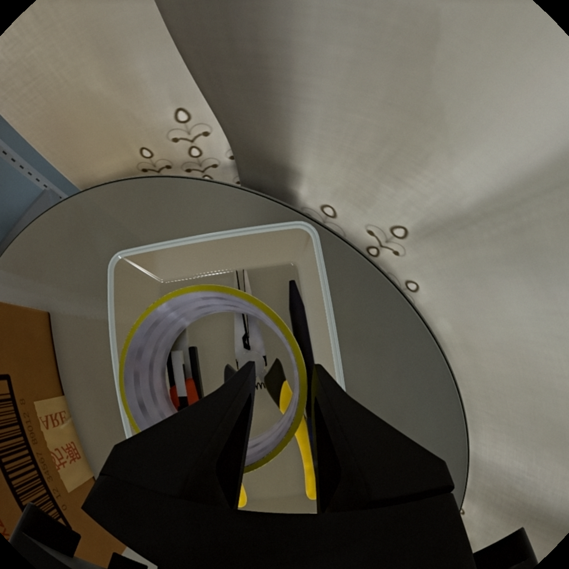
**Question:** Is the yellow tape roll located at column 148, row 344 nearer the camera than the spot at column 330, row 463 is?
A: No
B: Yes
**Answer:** A: No

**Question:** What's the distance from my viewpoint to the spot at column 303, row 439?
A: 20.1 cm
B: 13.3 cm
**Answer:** B: 13.3 cm

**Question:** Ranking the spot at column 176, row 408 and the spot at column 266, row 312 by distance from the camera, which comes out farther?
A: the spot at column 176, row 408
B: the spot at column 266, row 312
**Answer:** A: the spot at column 176, row 408

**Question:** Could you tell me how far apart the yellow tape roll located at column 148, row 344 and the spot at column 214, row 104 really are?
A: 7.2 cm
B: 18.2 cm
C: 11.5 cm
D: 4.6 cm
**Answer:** C: 11.5 cm

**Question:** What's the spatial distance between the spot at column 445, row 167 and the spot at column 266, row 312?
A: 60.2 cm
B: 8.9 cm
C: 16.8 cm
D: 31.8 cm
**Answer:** B: 8.9 cm

